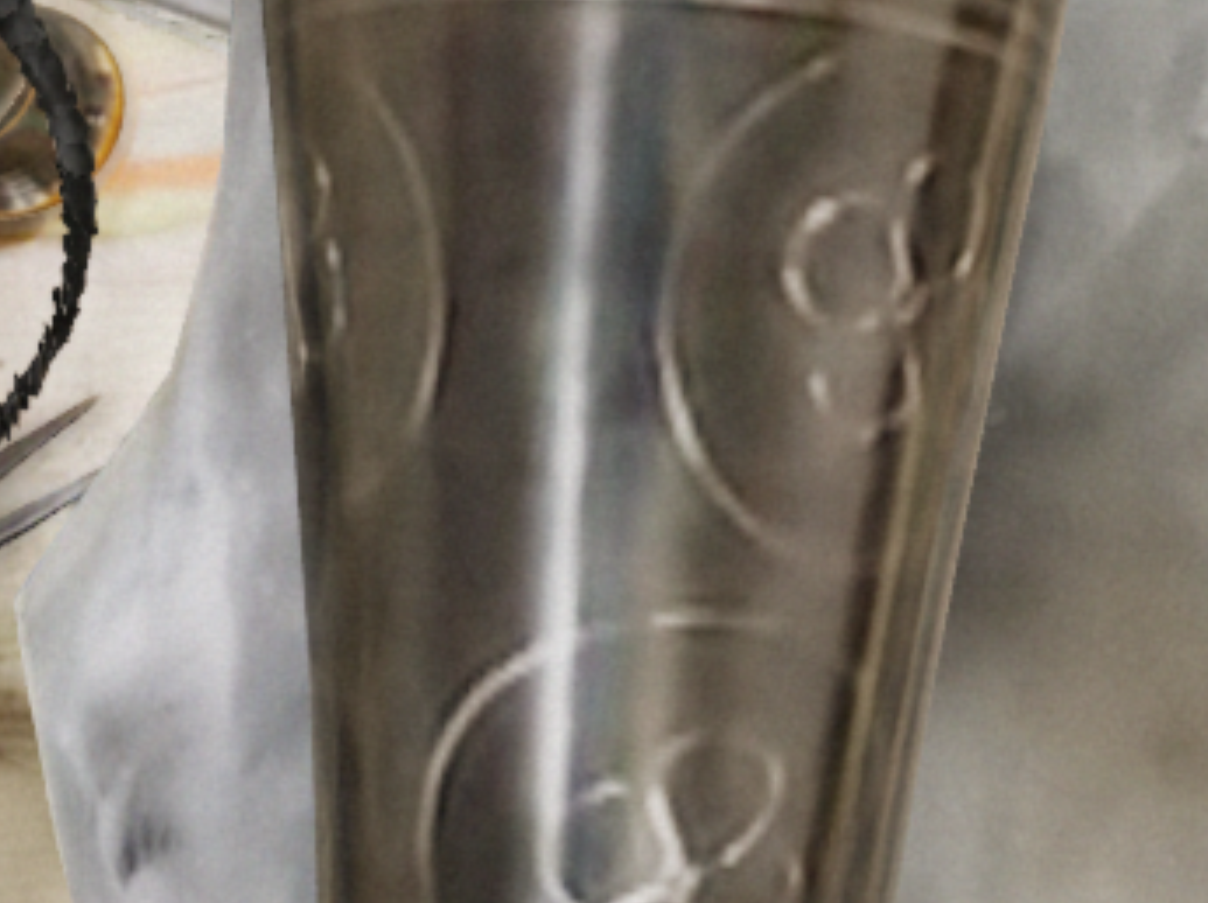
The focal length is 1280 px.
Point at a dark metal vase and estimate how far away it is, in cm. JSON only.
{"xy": [554, 789], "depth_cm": 11.7}
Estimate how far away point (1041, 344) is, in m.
0.175
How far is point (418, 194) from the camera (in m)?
0.118
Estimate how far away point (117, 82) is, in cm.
49.9
